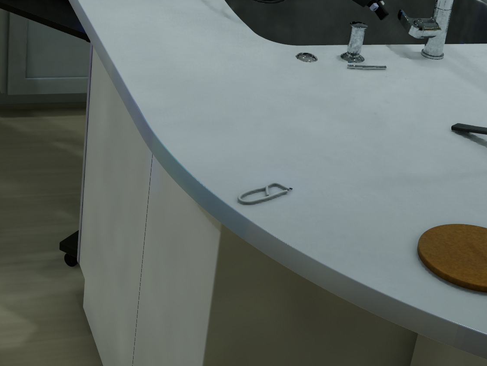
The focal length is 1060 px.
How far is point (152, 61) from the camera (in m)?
2.109
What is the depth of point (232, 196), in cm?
167.0
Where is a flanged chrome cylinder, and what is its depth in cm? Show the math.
Pixel: (356, 28)
Edge pixels: (351, 53), (359, 21)
Size in the image = √((359 − 351)² + (53 − 21)²) = 33 px
Physical size ≈ 6.8 cm
Distance = focal length × physical size ÷ size in the image = 1060 × 6.8 ÷ 33 = 218.4 cm
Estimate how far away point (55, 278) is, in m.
3.010
